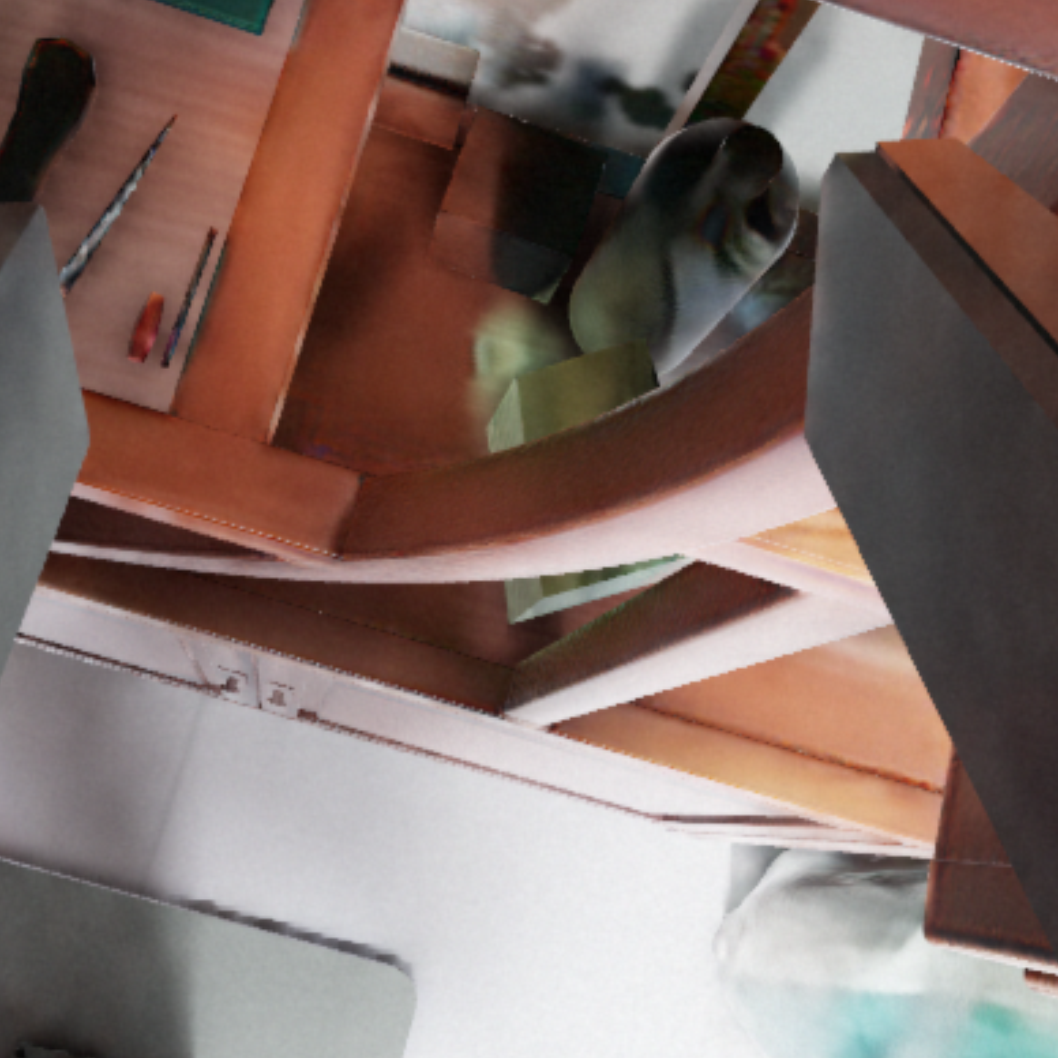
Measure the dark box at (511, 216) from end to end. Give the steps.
True size: about 9.4 cm
Edge pixels: (488, 283), (543, 131)
Size in the image = sqrt((543 - 488)^2 + (283 - 131)^2) = 162 px
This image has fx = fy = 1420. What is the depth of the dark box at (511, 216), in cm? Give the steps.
Distance from the camera = focal length * true size / size in the image = 1420 * 9.4 / 162 = 82.4 cm
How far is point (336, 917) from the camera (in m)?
1.348
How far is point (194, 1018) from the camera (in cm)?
129.0
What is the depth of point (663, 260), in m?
0.681
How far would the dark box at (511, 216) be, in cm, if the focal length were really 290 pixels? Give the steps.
Distance from the camera = focal length * true size / size in the image = 290 * 9.4 / 162 = 16.8 cm
